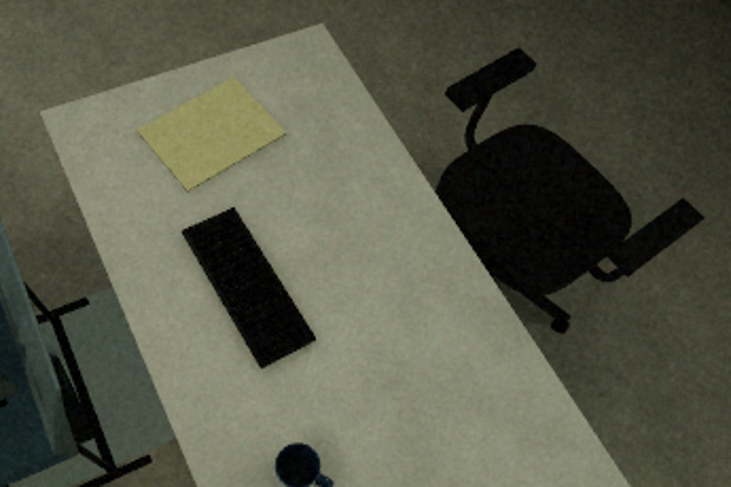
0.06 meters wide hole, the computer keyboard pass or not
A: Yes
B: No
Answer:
B: No
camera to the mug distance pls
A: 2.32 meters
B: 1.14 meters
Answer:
B: 1.14 meters
